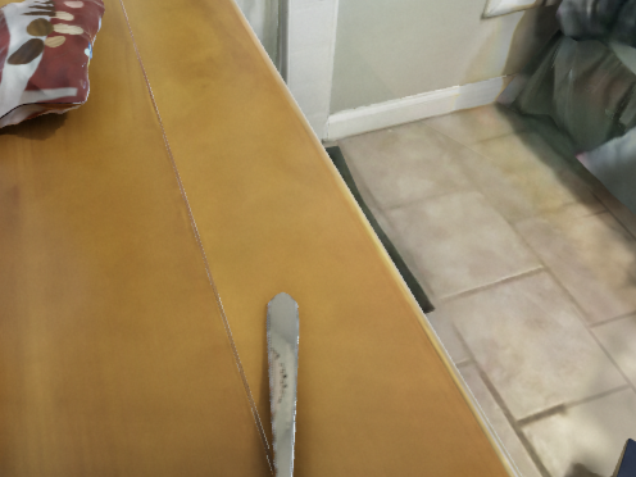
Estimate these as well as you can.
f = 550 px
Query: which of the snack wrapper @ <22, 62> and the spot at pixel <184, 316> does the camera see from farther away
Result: The snack wrapper @ <22, 62>
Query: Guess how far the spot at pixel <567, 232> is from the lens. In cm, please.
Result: 146.3 cm
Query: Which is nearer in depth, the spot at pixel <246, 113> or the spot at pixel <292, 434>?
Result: The spot at pixel <292, 434>
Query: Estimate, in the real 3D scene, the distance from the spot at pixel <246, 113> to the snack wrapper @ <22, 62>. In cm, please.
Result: 12.6 cm
